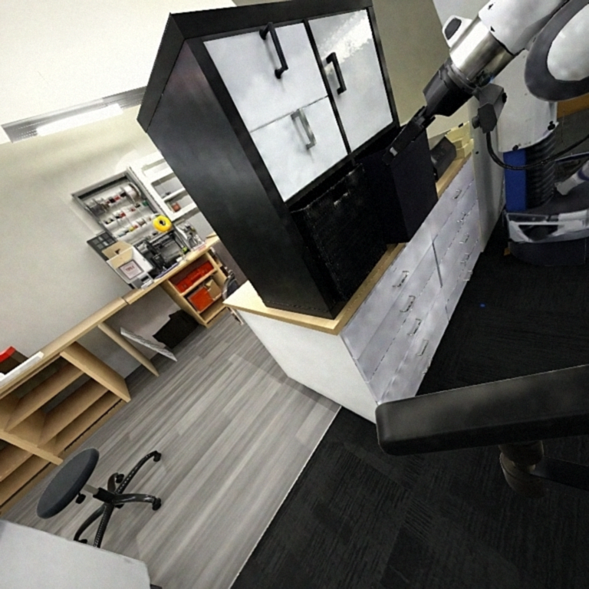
Query: Distance, the counter drawer at (407, 294) to the black cabinet at (261, 87)?
Result: Around 913 millimetres.
Query: Estimate depth: the black cabinet at (261, 87).
Result: Around 549 millimetres.
Query: Calculate the distance from pixel (573, 308) to pixel (434, 546).
Result: Around 1364 millimetres.
Query: Say which is more distant from the camera: pixel (434, 546) or pixel (573, 308).
Result: Pixel (573, 308).
Query: How far from pixel (456, 374) is pixel (564, 360)?
Result: Around 443 millimetres.
Query: Report the point-to-point distance between pixel (529, 290) and pixel (297, 153).
Result: Around 1726 millimetres.
Query: Of the two, the counter drawer at (407, 294) and pixel (343, 114), which one is farther back?
Result: The counter drawer at (407, 294).
